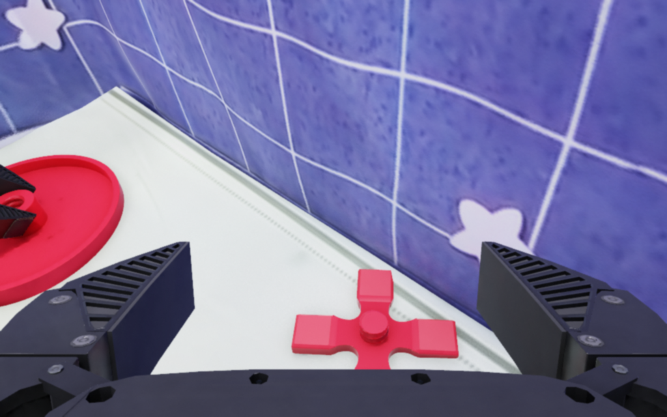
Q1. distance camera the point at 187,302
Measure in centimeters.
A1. 17.6 cm

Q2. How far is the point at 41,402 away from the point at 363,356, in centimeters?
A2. 29.0 cm

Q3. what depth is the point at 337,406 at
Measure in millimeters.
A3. 66 mm

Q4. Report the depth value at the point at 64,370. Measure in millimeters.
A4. 99 mm

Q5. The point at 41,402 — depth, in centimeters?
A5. 9.7 cm

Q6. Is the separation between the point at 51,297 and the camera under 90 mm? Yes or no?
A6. no

